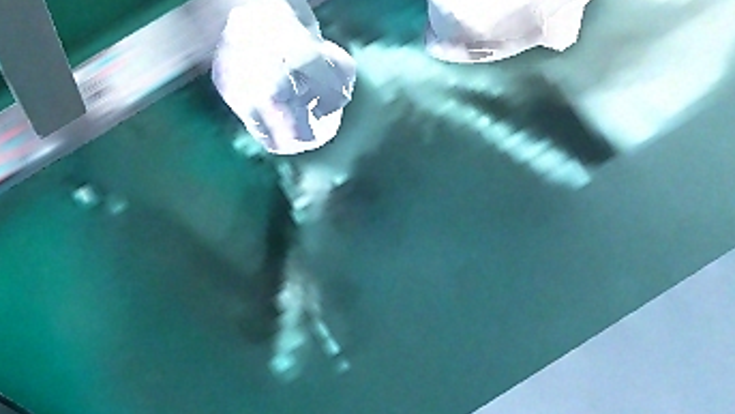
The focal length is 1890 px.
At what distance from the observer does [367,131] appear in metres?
1.300

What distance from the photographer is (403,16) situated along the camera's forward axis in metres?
1.315

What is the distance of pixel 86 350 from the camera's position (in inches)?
49.72

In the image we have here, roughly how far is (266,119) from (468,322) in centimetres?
19.3

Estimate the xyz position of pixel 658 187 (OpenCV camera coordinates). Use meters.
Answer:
(0.198, -0.013, 1.305)

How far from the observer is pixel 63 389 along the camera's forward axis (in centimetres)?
125.7

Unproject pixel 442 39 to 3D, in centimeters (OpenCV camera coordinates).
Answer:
(5.1, -11.4, 130.2)

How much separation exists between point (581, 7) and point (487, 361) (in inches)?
9.91

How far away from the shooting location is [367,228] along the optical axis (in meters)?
1.288

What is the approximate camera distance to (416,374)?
127.4cm

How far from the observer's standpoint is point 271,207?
1287 millimetres

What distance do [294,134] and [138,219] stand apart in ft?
0.398

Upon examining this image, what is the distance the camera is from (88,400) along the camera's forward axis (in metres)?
1.257

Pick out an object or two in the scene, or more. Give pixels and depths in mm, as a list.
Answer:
- crumpled wipe [294,69]: 1276 mm

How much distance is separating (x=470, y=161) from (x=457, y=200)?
0.028 meters
